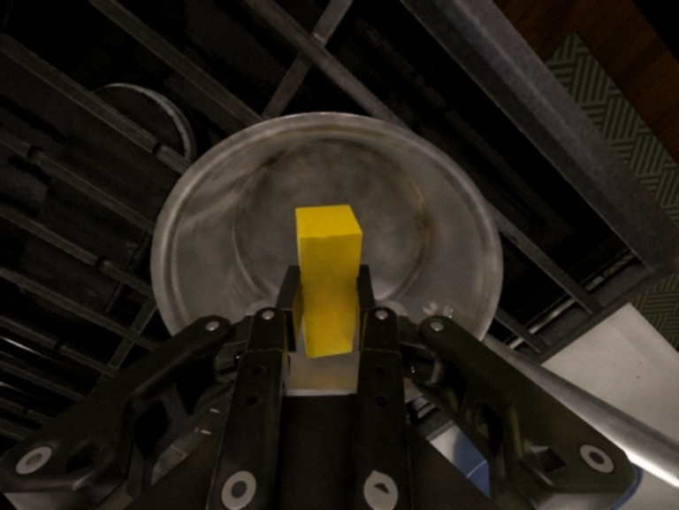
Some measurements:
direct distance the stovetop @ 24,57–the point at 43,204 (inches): 4.5
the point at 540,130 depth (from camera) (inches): 7.1
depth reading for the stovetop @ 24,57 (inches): 6.5
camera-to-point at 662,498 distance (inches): 16.3
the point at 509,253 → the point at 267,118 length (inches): 9.1
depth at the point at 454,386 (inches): 4.2
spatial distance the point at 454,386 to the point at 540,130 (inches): 6.5
